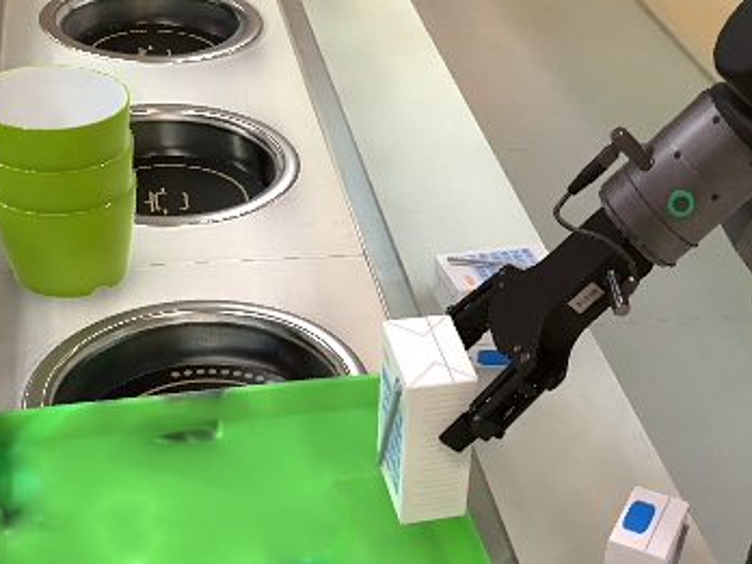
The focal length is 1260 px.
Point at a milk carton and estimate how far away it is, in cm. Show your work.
Location: (411, 392)
Endpoints: (424, 520), (431, 315)
Apparent size = sqrt((431 - 424)**2 + (520 - 315)**2) = 205 px
Physical size ~ 12.0 cm
Distance from the camera = focal length * physical size / apparent size = 1260 * 12.0 / 205 = 73.8 cm
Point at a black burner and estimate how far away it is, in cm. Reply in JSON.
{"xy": [178, 186], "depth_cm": 119.2}
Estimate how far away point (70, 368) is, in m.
0.900
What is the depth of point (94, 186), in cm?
90.2
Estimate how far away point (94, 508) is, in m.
0.779
